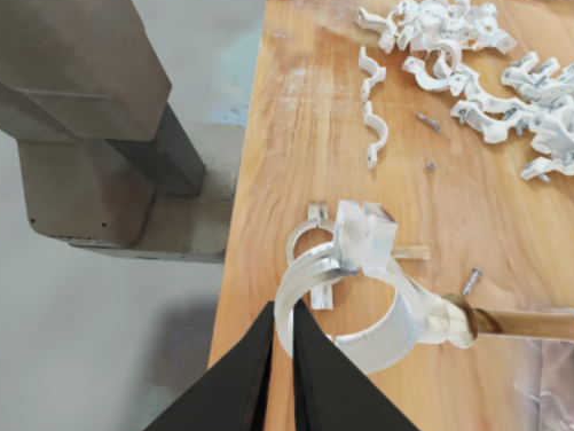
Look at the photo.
Give me the direct distance from the white plastic clamp at <377, 120> to the loose clamp at <490, 39>. 25.7 cm
depth from camera for the loose clamp at <490, 39> 32.1 cm
how far away is the white metal clamp at <374, 229> from the camera in this shot 7.9 cm
Find the depth of the white plastic clamp at <377, 120>. 26.2 cm
At what distance from the camera does the spot at <300, 397> appear? 8.3 cm
